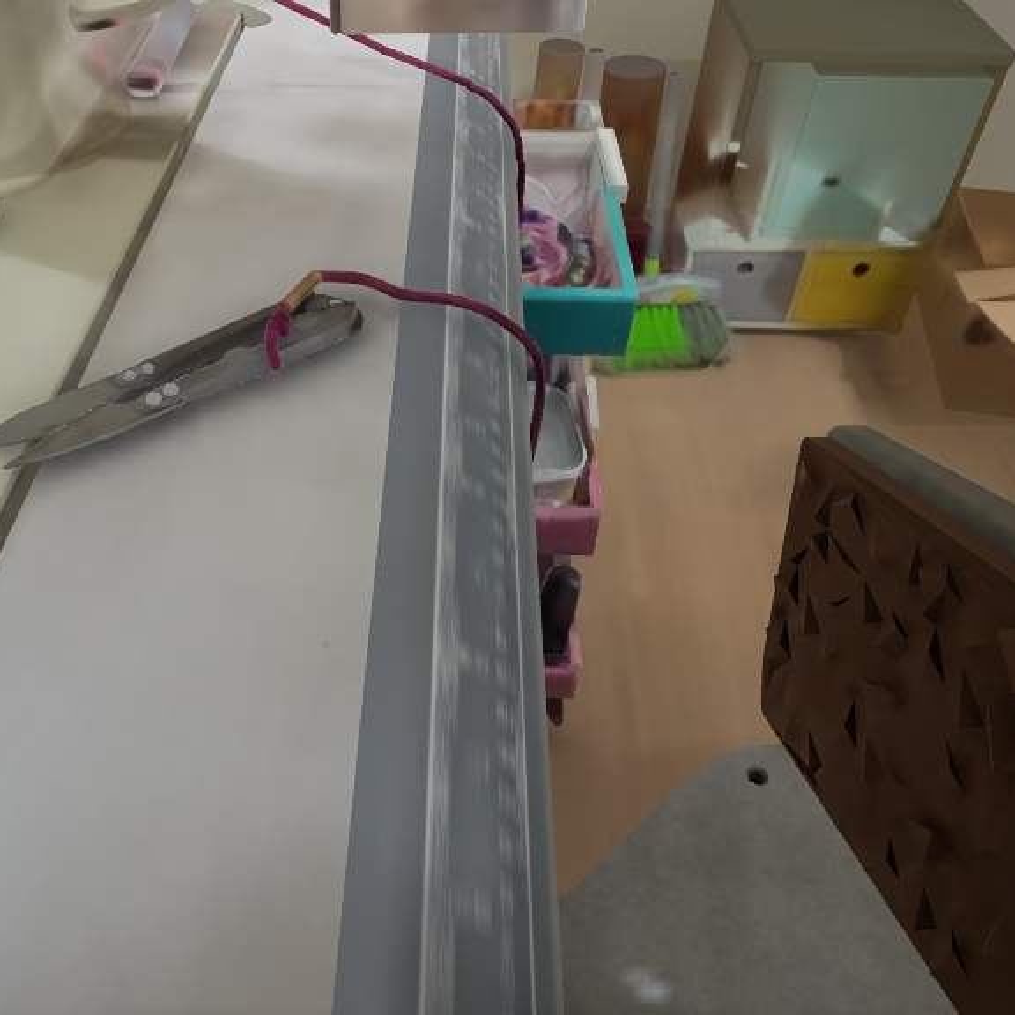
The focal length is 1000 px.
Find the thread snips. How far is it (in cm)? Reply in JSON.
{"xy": [323, 323], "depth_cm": 26.5}
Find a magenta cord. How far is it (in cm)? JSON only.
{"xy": [399, 295], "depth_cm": 27.7}
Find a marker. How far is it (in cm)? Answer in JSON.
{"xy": [140, 74], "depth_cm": 37.4}
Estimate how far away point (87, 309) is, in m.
0.280
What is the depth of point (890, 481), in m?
0.070
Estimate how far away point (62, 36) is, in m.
0.338
